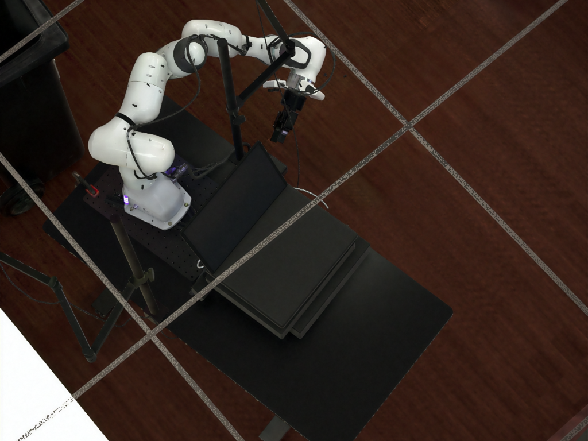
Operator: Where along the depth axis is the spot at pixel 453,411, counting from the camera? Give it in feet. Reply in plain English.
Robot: Somewhere near 17.0 ft.
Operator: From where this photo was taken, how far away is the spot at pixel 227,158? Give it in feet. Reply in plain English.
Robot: It's roughly 15.2 ft from the lens.
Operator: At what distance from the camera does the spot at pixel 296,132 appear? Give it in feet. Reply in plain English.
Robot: The spot at pixel 296,132 sits about 18.3 ft away.
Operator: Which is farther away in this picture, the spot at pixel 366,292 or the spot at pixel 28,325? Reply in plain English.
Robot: Farther: the spot at pixel 28,325
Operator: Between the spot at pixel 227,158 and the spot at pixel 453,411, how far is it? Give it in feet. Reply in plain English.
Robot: Roughly 4.3 ft in a straight line.
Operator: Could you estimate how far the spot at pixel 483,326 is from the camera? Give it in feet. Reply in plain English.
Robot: Approximately 17.4 ft.
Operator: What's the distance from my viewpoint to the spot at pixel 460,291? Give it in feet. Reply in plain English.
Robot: Estimated at 17.5 ft.
